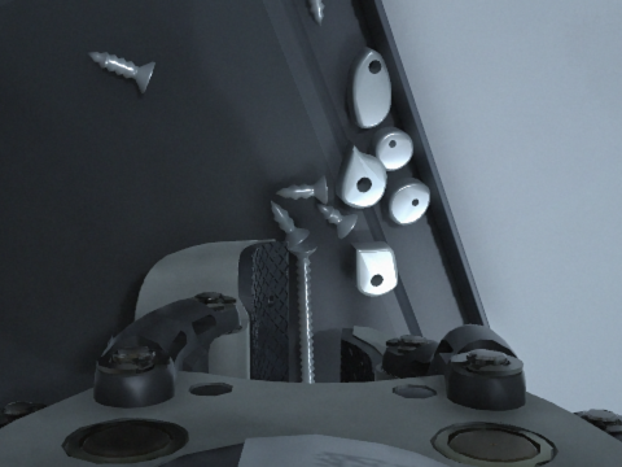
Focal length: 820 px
Input: Find the depth of the spot at 4,167. Use centimetres.
Output: 16.0
Input: Does the spot at 284,361 sit beyond the 11 cm mark from the camera? (yes/no)
Output: Yes.
Input: How far does the camera sit from the small grey fitting near 382,269? Use centimetres.
Output: 18.7
Input: Quick one: depth of the silver cam fitting near 363,91? Use centimetres.
Output: 17.4
Input: What's the depth of the spot at 26,86 in this frame? Use centimetres.
Output: 15.6
Input: Which is nearer to us in this shot, the long screw near 299,252 or the spot at 582,143?
Output: long screw near 299,252
Input: Of the spot at 11,384 and the spot at 136,358, is the latter farther from the camera? (yes/no)
Output: No.
Input: How much distance separates the camera from the spot at 574,109? Use centimetres.
Output: 20.2
